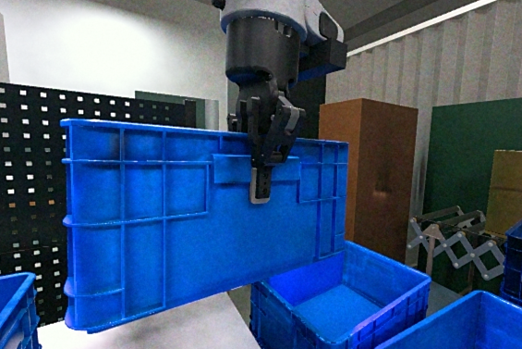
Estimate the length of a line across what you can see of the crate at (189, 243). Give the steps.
Physical span ≈ 29.3 cm
Edges: (64, 225), (343, 237)
Apparent span = sqrt((343 - 64)^2 + (237 - 225)^2) = 279 px
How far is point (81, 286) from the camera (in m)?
0.183
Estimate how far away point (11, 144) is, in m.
0.639
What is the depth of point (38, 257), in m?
0.695
